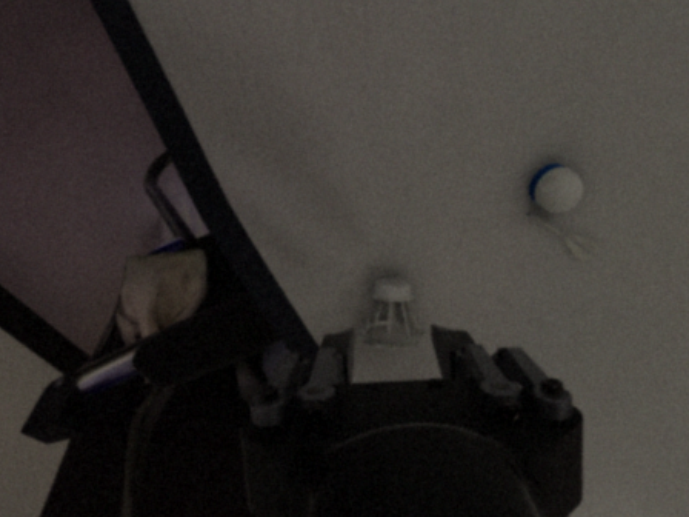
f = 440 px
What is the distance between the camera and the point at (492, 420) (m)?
About 0.114 meters.
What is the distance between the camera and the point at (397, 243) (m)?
About 0.269 meters.
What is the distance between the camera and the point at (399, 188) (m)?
About 0.250 meters.
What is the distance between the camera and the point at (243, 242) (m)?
About 0.249 meters.
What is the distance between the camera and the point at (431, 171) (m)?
About 0.248 meters.
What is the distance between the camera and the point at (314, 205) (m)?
About 0.245 meters.
